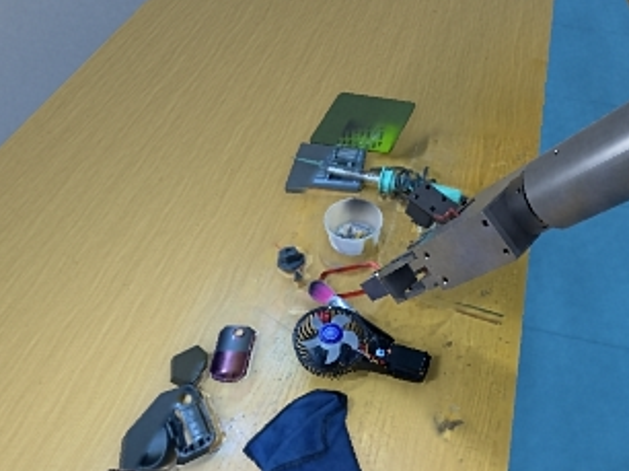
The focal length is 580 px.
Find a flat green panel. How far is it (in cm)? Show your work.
Location: (354, 122)
Edges: (325, 117), (402, 128)
Size in the image = √((402 − 325)² + (128 − 117)²) = 78 px
True size ≈ 11.4 cm
Distance from the camera = focal length × true size / size in the image = 580 × 11.4 / 78 = 84.8 cm
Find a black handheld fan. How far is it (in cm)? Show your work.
Location: (399, 356)
Edges: (292, 340), (406, 346)
Size in the image = √((406 − 292)² + (346 − 340)²) = 114 px
True size ≈ 11.7 cm
Distance from the camera = focal length × true size / size in the image = 580 × 11.7 / 114 = 59.5 cm
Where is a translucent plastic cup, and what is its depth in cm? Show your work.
Location: (356, 212)
Edges: (325, 226), (379, 226)
Size in the image = 379 − 325 = 54 px
True size ≈ 6.6 cm
Distance from the camera = focal length × true size / size in the image = 580 × 6.6 / 54 = 70.9 cm
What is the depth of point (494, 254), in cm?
38.0
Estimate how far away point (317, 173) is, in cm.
75.3
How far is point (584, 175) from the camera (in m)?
0.325
